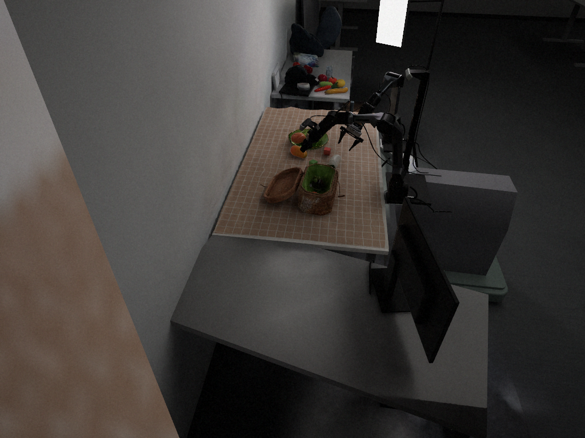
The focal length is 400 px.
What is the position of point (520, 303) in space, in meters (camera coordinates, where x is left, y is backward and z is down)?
(-1.405, -2.450, 0.522)

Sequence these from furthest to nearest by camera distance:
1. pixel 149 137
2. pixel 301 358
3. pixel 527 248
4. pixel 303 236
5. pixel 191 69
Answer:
pixel 527 248 → pixel 303 236 → pixel 191 69 → pixel 301 358 → pixel 149 137

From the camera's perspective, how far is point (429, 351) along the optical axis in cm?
121.8

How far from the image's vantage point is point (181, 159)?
1.41 m

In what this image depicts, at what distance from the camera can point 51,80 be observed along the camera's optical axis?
0.74 metres

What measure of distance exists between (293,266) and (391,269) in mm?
403

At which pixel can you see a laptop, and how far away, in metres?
[289,89], 3.089 metres

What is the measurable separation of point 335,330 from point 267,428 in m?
0.79

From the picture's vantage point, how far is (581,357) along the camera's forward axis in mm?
2172

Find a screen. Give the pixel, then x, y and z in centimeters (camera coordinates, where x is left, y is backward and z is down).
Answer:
(415,288), at (-38.6, -125.0, 22.0)

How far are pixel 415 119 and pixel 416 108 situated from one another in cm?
6.1

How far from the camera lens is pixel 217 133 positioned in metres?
1.81

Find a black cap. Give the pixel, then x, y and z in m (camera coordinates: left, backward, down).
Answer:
(295, 72), at (-0.020, -3.132, -1.153)

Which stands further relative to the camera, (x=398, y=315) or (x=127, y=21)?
(x=398, y=315)

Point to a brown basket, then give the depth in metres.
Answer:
(285, 179), 2.053 metres

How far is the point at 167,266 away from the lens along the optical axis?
4.475 ft

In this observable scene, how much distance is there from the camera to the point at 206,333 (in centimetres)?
139.1

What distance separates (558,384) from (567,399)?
0.254 ft

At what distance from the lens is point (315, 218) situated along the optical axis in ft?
6.18

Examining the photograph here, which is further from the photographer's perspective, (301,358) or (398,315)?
(398,315)

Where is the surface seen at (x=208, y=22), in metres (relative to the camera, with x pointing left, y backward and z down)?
(0.327, -1.555, -0.769)
